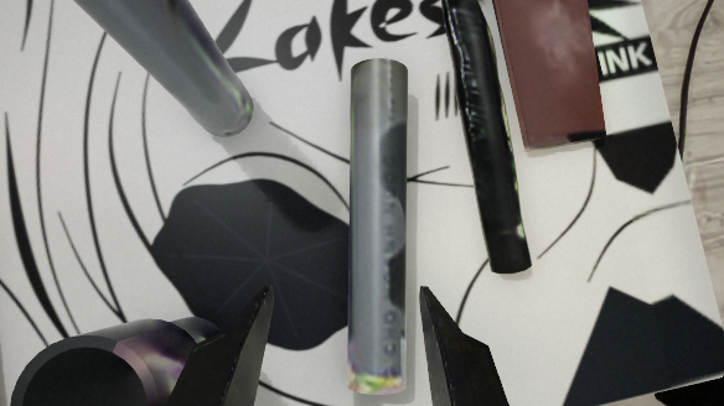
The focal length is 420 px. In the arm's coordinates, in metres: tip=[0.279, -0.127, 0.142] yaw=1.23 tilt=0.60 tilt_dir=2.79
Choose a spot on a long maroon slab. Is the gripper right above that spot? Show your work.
Long maroon slab: at (553, 110)
Where the gripper would land: (350, 283)
Error right in the image ≈ 0.097 m
Error up in the image ≈ 0.081 m
Image right, in the arm's axes = (cos(yaw), sin(yaw)) = (cos(1.23), sin(1.23)) = (0.334, 0.942)
Image up, in the arm's axes = (-sin(yaw), cos(yaw)) = (-0.942, 0.334)
Move = error right · image right + error up · image up = 0.097 · (0.334, 0.942) + 0.081 · (-0.942, 0.334) = (-0.044, 0.118) m
Target = tip + move = (0.279, -0.127) + (-0.044, 0.118) = (0.235, -0.009) m
Length of the move = √((-0.044)² + 0.118²) = 0.126 m
Lined up (within 0.02 m)? 0.126 ≥ 0.02, so no
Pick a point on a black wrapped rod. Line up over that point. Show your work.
Black wrapped rod: at (465, 57)
Where the gripper would land: (350, 283)
Error right in the image ≈ 0.055 m
Error up in the image ≈ 0.106 m
Image right, in the arm's axes = (cos(yaw), sin(yaw)) = (cos(1.23), sin(1.23)) = (0.334, 0.942)
Image up, in the arm's axes = (-sin(yaw), cos(yaw)) = (-0.942, 0.334)
Move = error right · image right + error up · image up = 0.055 · (0.334, 0.942) + 0.106 · (-0.942, 0.334) = (-0.081, 0.087) m
Target = tip + move = (0.279, -0.127) + (-0.081, 0.087) = (0.198, -0.040) m
Length of the move = √((-0.081)² + 0.087²) = 0.119 m
Lined up to begin with (within 0.02 m)? 0.119 ≥ 0.02, so no
